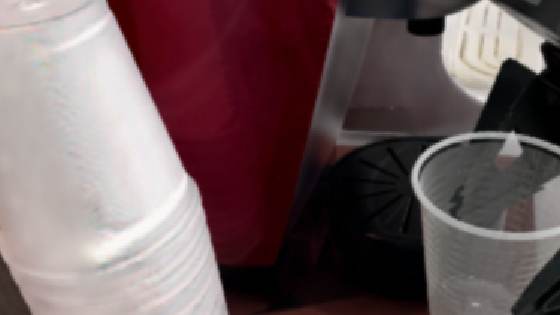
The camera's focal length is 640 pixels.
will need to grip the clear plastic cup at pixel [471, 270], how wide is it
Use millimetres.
57 millimetres

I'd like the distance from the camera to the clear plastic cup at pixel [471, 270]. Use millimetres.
241 millimetres

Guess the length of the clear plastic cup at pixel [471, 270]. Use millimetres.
87 millimetres

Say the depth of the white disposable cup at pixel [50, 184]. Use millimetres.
208 millimetres

